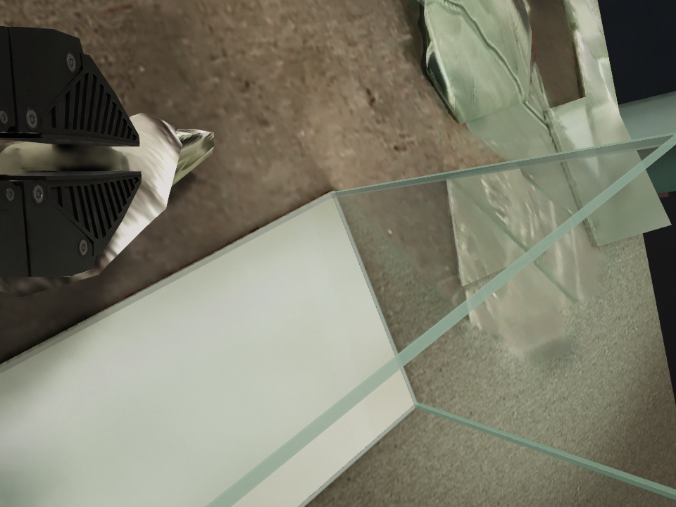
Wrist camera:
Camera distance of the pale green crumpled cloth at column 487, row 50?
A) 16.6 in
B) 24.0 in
B) 24.0 in
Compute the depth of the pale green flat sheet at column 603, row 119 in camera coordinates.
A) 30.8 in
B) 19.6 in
A) 30.8 in
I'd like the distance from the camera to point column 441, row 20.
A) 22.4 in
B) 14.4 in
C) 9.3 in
A) 22.4 in
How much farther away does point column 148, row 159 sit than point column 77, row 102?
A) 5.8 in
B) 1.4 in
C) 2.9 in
C) 2.9 in
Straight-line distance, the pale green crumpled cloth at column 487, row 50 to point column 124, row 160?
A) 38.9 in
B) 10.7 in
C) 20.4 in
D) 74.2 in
C) 20.4 in
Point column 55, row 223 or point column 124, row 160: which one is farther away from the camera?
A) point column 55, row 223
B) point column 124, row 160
B) point column 124, row 160
